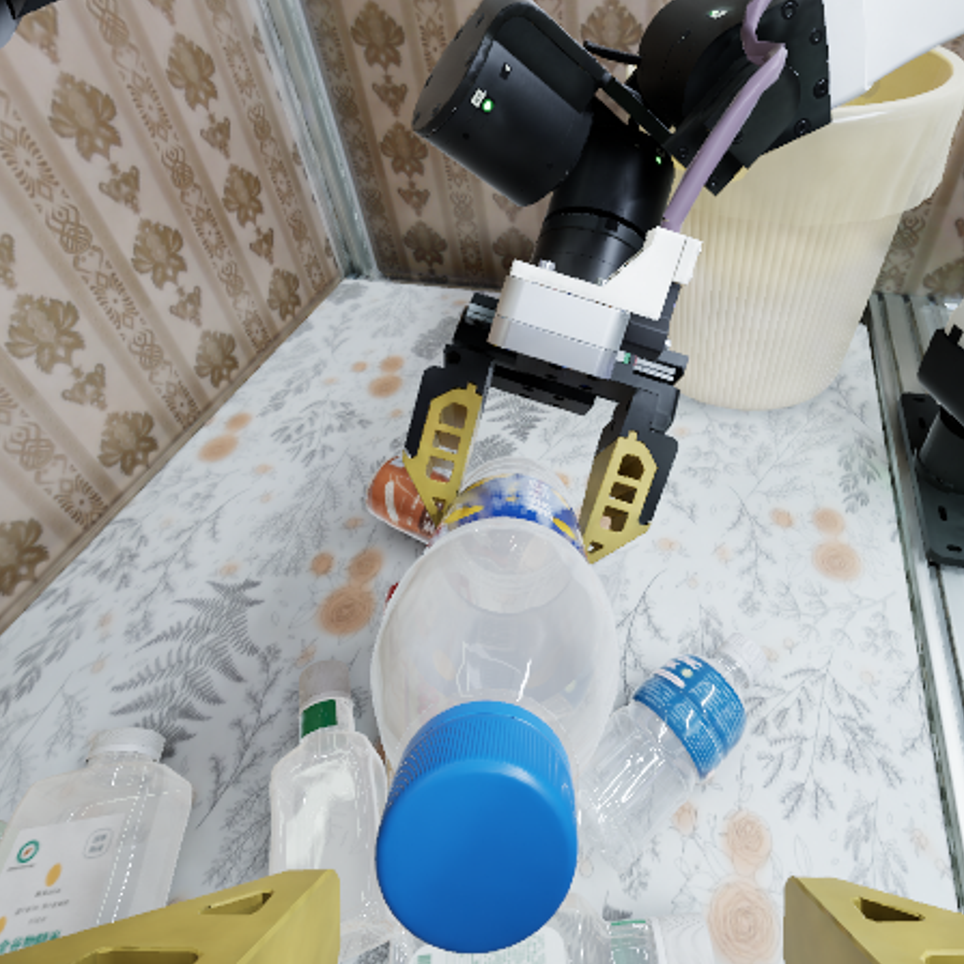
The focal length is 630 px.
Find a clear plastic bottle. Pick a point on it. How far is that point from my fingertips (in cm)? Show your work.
Where the fingertips would meet: pixel (561, 910), depth: about 8.0 cm
Clear plastic bottle: pixel (504, 571), depth: about 14.0 cm
Forward = object depth - fingertip depth = 14.0 - 8.0 = 6.0 cm
Right of the fingertips: about -1.3 cm
Down from the fingertips: about -2.8 cm
Distance = sqrt(forward^2 + right^2 + down^2) = sqrt(6.0^2 + (-1.3)^2 + (-2.8)^2) = 6.7 cm
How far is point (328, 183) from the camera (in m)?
0.856
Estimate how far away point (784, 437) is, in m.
0.619
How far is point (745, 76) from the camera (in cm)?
24.4
